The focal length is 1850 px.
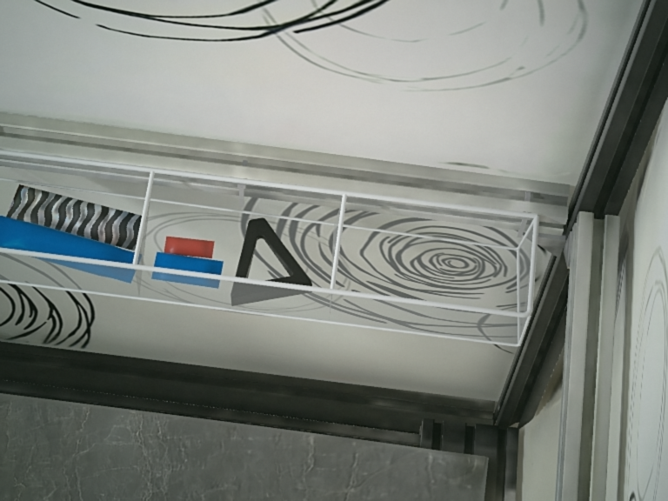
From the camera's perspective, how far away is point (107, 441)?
5.482 ft

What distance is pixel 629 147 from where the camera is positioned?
1.251m

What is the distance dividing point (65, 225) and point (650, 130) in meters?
0.439

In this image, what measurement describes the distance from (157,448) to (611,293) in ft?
1.760

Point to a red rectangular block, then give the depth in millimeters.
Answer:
[192,245], 1369 millimeters

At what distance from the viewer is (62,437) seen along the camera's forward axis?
1671mm

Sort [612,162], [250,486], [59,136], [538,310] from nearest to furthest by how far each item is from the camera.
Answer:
[612,162] < [59,136] < [538,310] < [250,486]

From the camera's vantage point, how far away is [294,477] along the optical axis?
5.463 ft

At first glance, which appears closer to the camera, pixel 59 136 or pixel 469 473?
pixel 59 136

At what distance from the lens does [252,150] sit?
53.35 inches

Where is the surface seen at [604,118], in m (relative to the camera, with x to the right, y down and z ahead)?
(0.182, -0.089, 1.245)

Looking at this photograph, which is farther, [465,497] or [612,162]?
[465,497]

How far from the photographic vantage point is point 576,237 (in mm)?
1318

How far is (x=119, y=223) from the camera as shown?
1.373 meters

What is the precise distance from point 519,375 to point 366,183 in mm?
337

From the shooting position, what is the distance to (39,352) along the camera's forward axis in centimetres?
175.5

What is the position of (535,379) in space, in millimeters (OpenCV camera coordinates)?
(178, 114, 1637)

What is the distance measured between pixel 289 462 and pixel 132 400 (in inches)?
6.38
